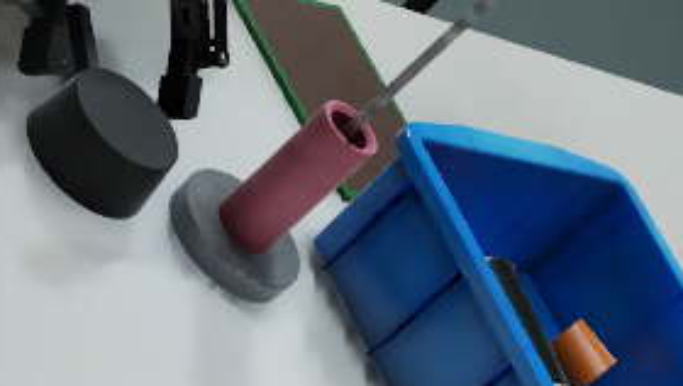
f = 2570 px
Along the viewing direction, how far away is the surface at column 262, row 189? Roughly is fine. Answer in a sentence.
The camera sees the surface at column 262, row 189 at a depth of 105 centimetres.
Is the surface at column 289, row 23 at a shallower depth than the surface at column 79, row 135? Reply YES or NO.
NO.
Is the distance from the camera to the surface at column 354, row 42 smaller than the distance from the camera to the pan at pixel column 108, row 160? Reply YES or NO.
NO.
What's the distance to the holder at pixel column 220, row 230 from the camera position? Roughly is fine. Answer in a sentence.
Relative to the camera, the holder at pixel column 220, row 230 sits at a depth of 106 centimetres.
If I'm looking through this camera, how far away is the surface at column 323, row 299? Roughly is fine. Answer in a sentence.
The surface at column 323, row 299 is at a depth of 111 centimetres.
